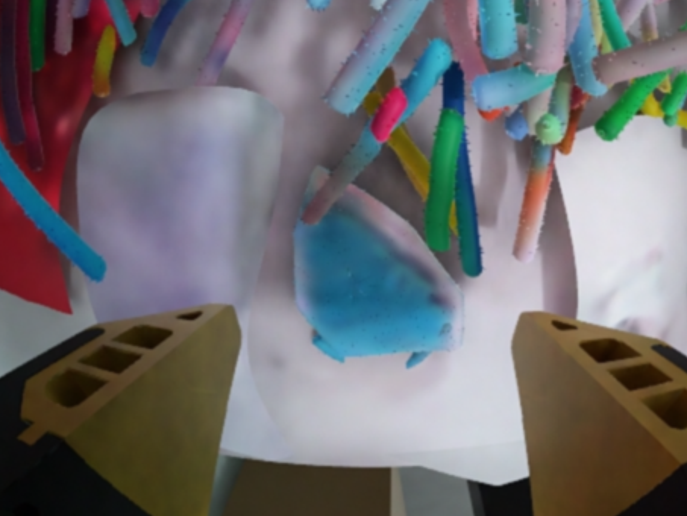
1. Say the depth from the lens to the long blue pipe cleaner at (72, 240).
About 6.9 cm
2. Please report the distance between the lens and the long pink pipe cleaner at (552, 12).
About 4.2 cm
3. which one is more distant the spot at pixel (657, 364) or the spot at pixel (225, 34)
The spot at pixel (225, 34)
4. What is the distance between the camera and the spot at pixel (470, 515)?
About 118.4 cm
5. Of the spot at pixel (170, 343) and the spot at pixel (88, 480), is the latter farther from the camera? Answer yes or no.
No
